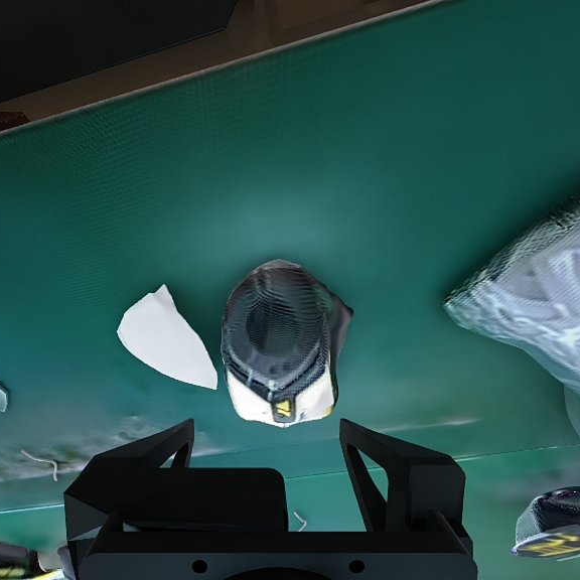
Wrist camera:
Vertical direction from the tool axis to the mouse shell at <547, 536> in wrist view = Down
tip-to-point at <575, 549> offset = Right: 27.3 cm, down: 15.2 cm, forward: 5.7 cm
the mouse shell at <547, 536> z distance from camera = 24.3 cm
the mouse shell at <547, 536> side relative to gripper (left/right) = Right
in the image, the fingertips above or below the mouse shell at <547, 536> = Above
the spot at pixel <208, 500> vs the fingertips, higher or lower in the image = Lower
